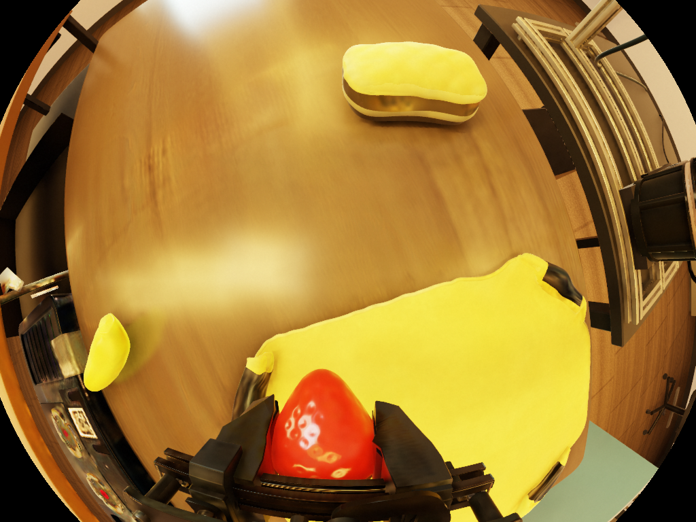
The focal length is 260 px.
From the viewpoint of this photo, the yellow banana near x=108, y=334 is 114 mm away.
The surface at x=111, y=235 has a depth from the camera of 150 mm.
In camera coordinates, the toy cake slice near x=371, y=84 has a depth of 118 mm.
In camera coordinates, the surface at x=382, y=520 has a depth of 44 mm.
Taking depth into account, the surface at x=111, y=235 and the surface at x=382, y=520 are 250 mm apart.
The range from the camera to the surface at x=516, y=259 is 143 mm.
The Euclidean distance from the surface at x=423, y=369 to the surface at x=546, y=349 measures 100 mm.
